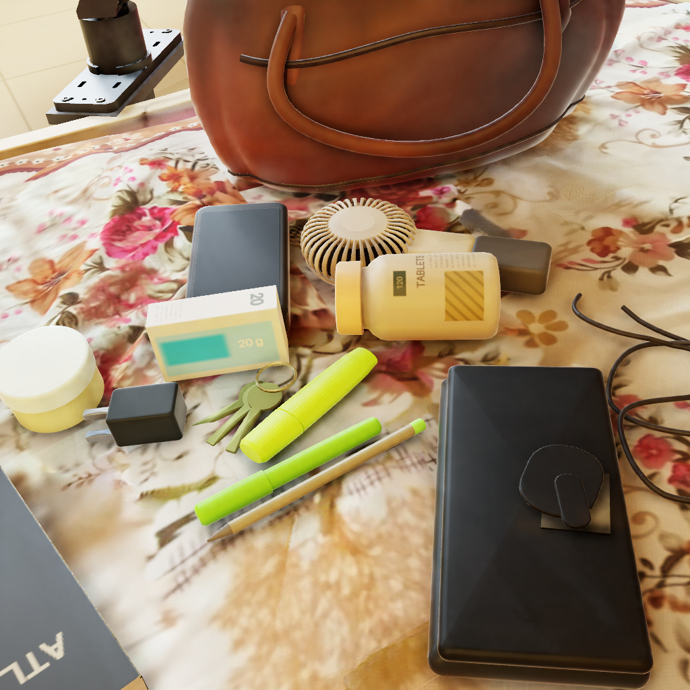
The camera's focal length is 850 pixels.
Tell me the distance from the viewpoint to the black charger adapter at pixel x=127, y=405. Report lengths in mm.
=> Close to 512 millimeters.
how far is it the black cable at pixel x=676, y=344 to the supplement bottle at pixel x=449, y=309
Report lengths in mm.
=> Close to 147 millimeters.
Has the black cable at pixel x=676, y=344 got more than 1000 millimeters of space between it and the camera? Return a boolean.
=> false
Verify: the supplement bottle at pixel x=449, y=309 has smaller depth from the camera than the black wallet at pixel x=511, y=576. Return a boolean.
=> false
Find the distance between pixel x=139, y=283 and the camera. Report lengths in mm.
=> Depth: 622 millimeters.
